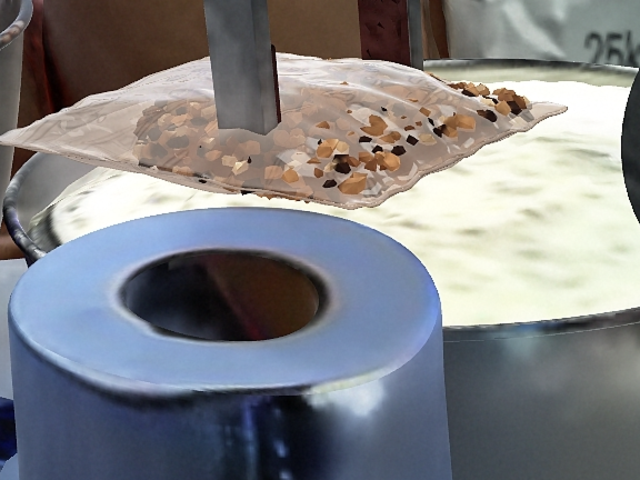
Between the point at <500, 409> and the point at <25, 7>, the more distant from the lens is the point at <25, 7>.
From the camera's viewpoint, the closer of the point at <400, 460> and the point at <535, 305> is the point at <400, 460>.
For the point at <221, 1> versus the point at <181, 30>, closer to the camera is the point at <221, 1>.
